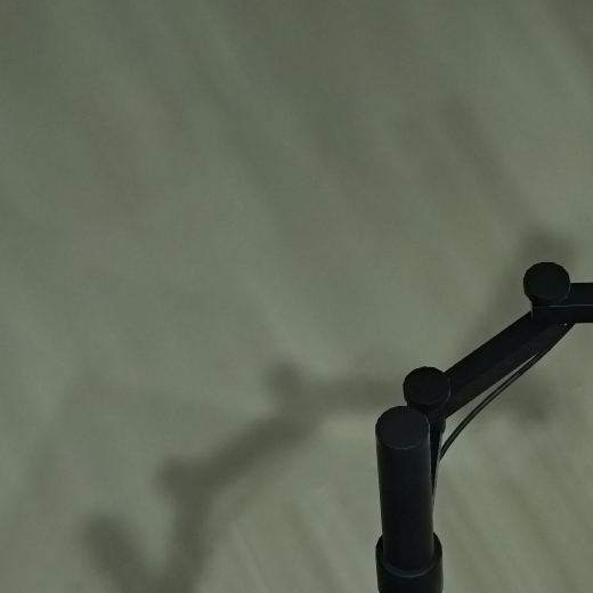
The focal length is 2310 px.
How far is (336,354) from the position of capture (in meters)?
2.99

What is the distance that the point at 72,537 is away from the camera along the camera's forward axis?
9.362ft

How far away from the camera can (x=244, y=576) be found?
9.200 ft

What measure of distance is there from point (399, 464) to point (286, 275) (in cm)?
169.5

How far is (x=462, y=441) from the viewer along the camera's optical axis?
9.513 feet

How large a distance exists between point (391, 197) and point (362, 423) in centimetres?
36.9

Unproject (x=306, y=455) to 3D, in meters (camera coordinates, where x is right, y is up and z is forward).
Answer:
(0.012, -0.200, 2.903)

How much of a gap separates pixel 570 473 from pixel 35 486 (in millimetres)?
670

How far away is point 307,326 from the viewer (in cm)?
302.3

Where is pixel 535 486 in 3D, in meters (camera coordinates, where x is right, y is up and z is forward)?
(0.296, -0.235, 2.853)

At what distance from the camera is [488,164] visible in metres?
3.17

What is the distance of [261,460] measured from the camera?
2.90m

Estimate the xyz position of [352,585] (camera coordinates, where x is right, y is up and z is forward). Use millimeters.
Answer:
(68, -350, 2786)

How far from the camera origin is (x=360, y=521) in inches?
111.79

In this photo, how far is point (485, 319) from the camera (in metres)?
3.01

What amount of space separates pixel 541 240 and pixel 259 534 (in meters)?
0.58
